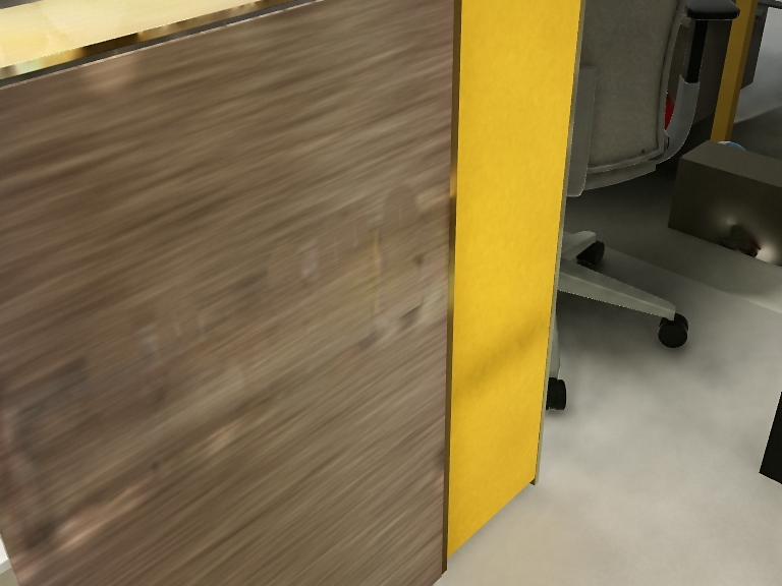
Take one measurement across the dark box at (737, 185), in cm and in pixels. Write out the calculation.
Actual span ≈ 26.7 cm
Edges: (721, 246), (747, 150)
Span in the image = √((747 − 721)² + (246 − 150)²) = 99 px
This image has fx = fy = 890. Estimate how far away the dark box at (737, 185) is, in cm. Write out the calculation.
Distance from the camera = focal length × actual span ÷ span in the image = 890 × 26.7 ÷ 99 = 240.0 cm
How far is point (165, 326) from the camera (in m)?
0.834
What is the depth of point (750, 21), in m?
2.562
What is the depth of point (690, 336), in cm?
204.7
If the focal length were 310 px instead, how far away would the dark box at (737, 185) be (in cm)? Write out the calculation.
Distance from the camera = focal length × actual span ÷ span in the image = 310 × 26.7 ÷ 99 = 83.6 cm
